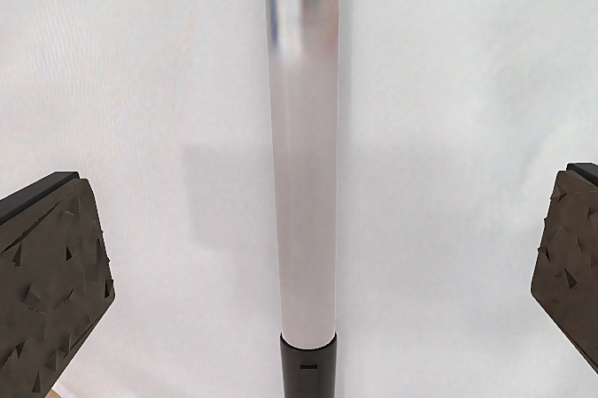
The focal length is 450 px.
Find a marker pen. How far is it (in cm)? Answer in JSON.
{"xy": [306, 321], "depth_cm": 11.4}
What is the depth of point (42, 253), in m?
0.06
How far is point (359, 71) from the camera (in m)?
0.10
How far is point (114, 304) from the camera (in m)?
0.13
